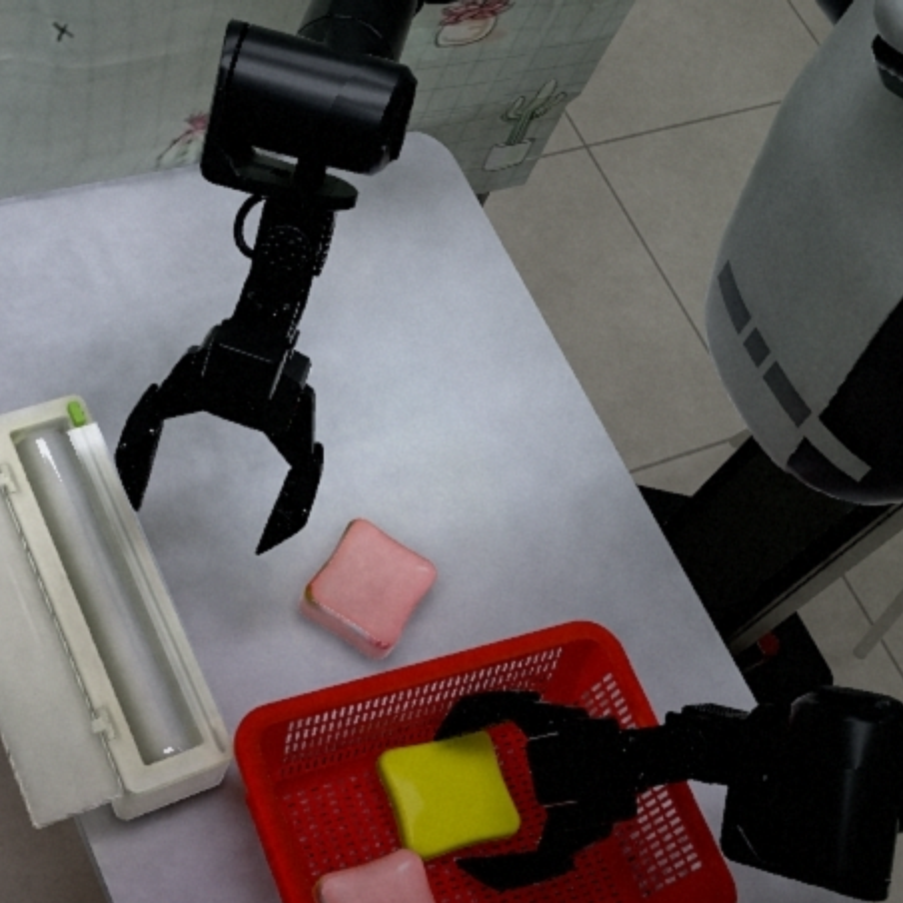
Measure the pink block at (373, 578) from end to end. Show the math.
Real size ≈ 9.6 cm
Edge pixels: (337, 635), (397, 543)
Size in the image = √((397 − 337)² + (635 − 543)²) = 110 px
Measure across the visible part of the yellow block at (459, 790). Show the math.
Real size ≈ 9.7 cm
Edge pixels: (391, 809), (503, 779)
Size in the image = √((503 − 391)² + (809 − 779)²) = 116 px
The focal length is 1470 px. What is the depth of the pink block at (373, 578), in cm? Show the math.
Distance = focal length × real size ÷ size in the image = 1470 × 9.6 ÷ 110 = 128.3 cm
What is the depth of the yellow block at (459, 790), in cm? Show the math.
Distance = focal length × real size ÷ size in the image = 1470 × 9.7 ÷ 116 = 122.9 cm
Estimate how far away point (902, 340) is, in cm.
91.7
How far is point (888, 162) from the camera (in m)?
0.886
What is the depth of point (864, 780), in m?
0.942
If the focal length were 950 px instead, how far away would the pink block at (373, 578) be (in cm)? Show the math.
Distance = focal length × real size ÷ size in the image = 950 × 9.6 ÷ 110 = 82.9 cm
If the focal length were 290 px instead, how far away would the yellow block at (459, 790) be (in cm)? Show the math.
Distance = focal length × real size ÷ size in the image = 290 × 9.7 ÷ 116 = 24.2 cm
